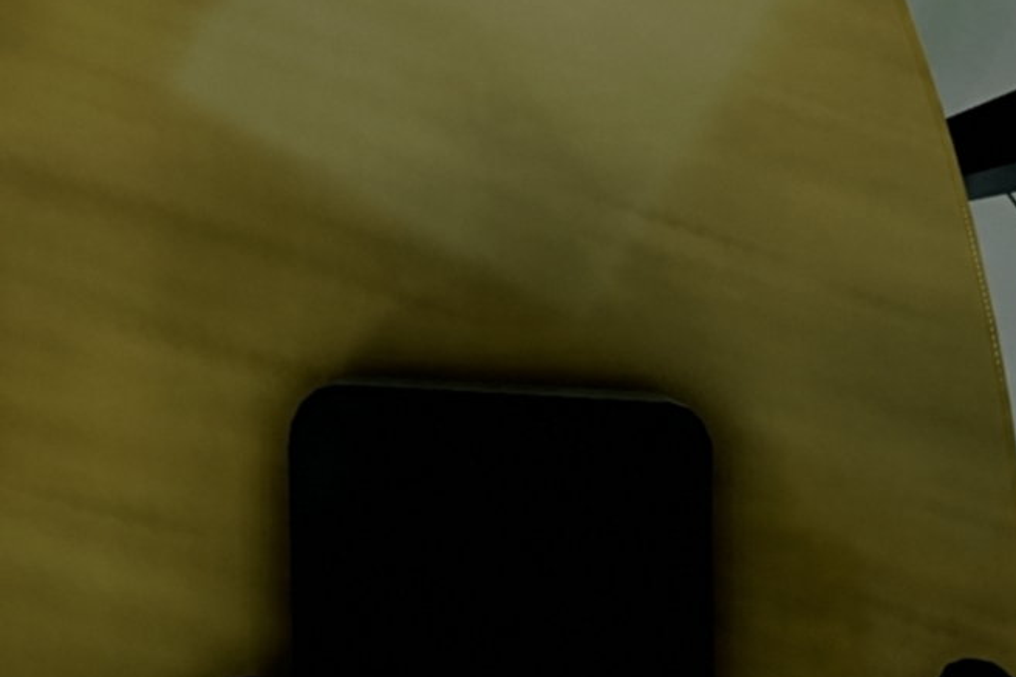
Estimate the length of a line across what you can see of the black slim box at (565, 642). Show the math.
True size ~ 4.6 cm
Edges: (292, 646), (714, 641)
Size in pixels = sqrt((714 - 292)**2 + (646 - 641)**2) = 422 px
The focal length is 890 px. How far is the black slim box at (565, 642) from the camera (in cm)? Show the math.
Depth = focal length * true size / size in pixels = 890 * 4.6 / 422 = 9.7 cm
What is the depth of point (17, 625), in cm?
11.1
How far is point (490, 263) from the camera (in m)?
0.113
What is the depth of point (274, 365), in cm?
11.2
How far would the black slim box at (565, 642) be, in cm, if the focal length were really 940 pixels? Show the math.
Depth = focal length * true size / size in pixels = 940 * 4.6 / 422 = 10.2 cm
